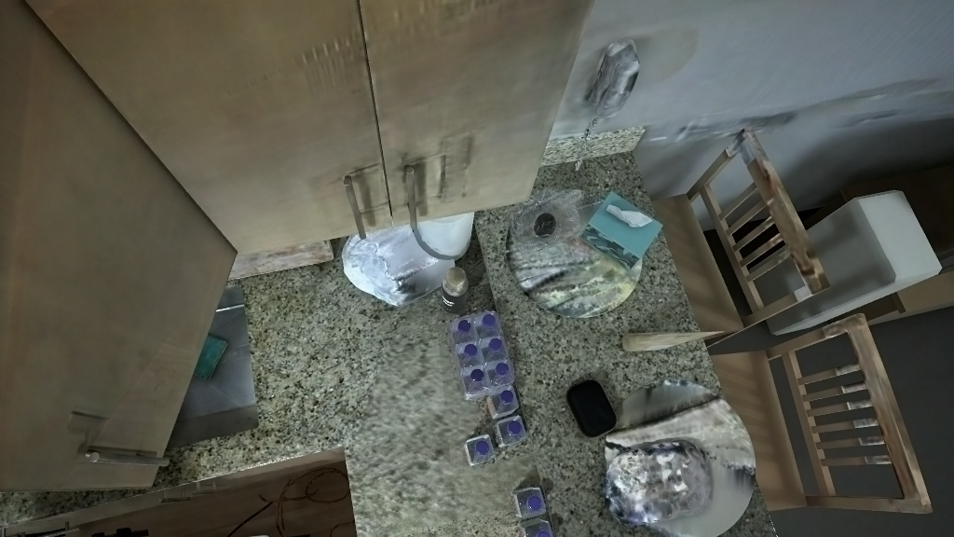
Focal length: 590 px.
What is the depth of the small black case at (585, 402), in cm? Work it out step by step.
True size ≈ 13.5 cm
Edge pixels: (576, 383), (602, 435)
Size in the image = sqrt((602 - 576)^2 + (435 - 383)^2) = 58 px
Depth = focal length * true size / size in the image = 590 * 13.5 / 58 = 137.3 cm
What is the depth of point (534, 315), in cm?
155.6
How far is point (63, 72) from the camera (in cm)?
57.1
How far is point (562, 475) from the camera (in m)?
1.43
